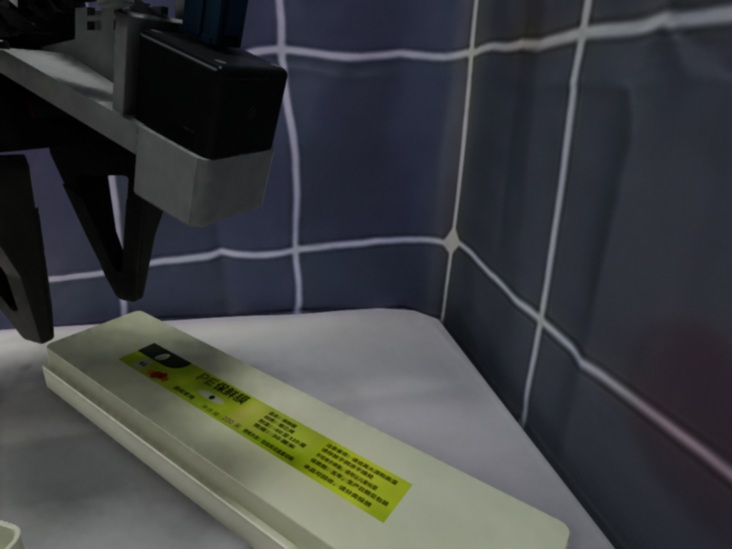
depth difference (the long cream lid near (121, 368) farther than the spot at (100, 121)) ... 16.8 cm
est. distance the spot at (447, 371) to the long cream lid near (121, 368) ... 23.4 cm
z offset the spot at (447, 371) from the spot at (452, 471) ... 13.7 cm
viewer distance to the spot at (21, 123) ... 14.6 cm
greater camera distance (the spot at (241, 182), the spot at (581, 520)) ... the spot at (581, 520)
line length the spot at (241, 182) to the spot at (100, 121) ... 4.2 cm
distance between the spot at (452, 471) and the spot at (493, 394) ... 12.4 cm
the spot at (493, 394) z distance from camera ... 34.4 cm
